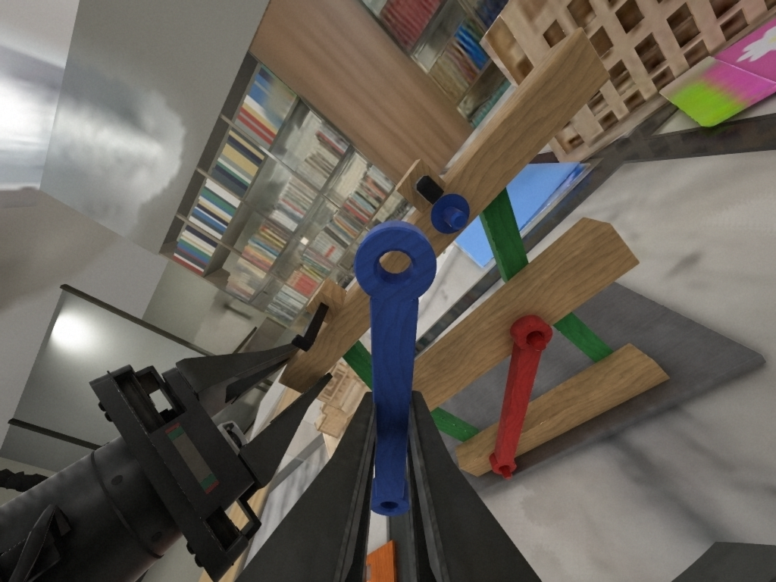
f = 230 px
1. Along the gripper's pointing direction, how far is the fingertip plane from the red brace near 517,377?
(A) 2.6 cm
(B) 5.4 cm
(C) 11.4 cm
B
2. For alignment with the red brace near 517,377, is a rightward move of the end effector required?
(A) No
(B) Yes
B
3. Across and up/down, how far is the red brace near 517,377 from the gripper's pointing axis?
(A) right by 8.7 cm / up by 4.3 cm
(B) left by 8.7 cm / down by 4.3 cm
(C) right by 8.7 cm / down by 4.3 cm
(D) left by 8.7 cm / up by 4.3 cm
C
